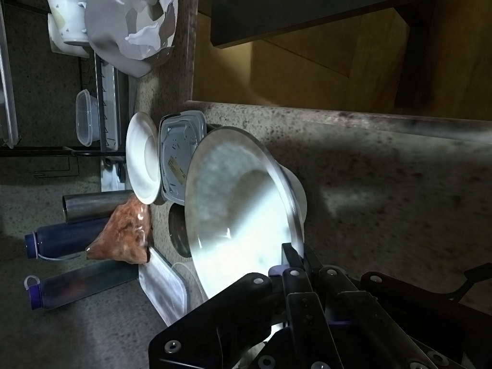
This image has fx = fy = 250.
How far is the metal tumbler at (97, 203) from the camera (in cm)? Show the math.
Physical size ~ 7.7 cm
Edges: (97, 192), (99, 218)
Size in pixels = sqrt((99 - 97)**2 + (218 - 192)**2) = 26 px
Distance from the camera = focal length * physical size / size in pixels = 250 * 7.7 / 26 = 74.0 cm
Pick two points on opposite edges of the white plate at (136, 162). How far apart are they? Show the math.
Physical size ~ 22.5 cm
Edges: (139, 111), (146, 204)
Size in pixels = sqrt((146 - 139)**2 + (204 - 111)**2) = 93 px
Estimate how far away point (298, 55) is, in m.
0.761
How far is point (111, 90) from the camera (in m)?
0.771
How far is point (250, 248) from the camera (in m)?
0.257
